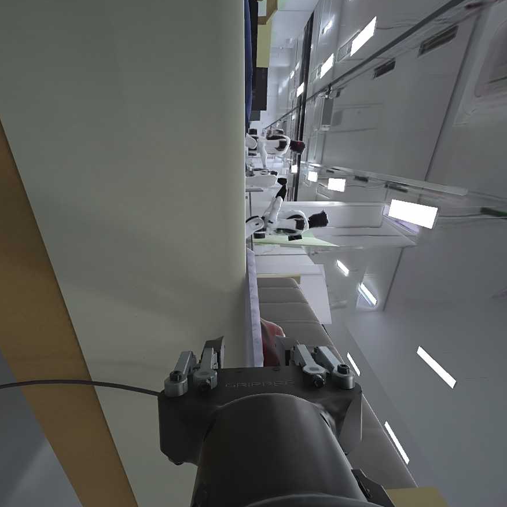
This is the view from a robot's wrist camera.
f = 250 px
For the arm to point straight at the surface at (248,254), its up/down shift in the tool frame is 3 inches up.
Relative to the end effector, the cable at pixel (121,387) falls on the left.
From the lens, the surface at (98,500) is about 14 inches away.
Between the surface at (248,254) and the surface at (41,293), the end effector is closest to the surface at (248,254).
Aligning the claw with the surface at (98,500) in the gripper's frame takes 8 inches to the left and 11 inches down.
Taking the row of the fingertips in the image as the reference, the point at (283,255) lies above it.
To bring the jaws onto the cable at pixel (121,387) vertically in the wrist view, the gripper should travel 2 inches down.
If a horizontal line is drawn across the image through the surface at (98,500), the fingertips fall above it.
